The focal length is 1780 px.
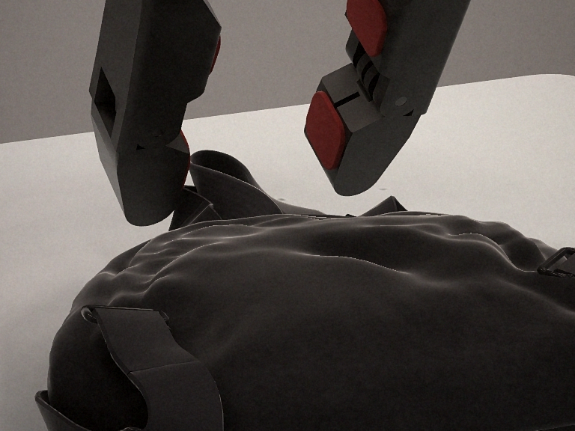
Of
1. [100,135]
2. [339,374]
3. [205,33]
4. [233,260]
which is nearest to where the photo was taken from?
[339,374]

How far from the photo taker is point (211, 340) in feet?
1.979

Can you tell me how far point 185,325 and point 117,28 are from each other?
0.178m

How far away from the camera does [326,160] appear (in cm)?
85.1

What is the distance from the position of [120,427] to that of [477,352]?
0.398ft

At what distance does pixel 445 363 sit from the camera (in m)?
0.587

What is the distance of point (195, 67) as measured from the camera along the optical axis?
751mm

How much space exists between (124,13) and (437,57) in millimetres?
154

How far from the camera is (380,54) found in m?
0.796

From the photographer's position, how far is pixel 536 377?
58.9 cm

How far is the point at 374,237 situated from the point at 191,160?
19.9 centimetres

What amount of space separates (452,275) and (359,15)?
0.202 m

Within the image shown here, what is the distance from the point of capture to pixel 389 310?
23.90 inches

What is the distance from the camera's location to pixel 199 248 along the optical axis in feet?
2.274

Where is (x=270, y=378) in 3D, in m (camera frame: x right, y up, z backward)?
(-0.005, -0.053, -0.577)

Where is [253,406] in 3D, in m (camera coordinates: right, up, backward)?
(-0.011, -0.062, -0.573)

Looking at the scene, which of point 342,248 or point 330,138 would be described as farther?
point 330,138

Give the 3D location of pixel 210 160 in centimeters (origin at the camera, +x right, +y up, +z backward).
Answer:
(-3.8, 2.7, -87.9)

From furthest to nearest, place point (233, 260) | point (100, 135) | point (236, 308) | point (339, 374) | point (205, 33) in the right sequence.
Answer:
point (100, 135)
point (205, 33)
point (233, 260)
point (236, 308)
point (339, 374)

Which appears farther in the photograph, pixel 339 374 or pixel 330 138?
pixel 330 138

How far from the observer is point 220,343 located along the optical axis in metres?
0.598

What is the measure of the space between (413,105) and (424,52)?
0.113 ft

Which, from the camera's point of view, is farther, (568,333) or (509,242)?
(509,242)
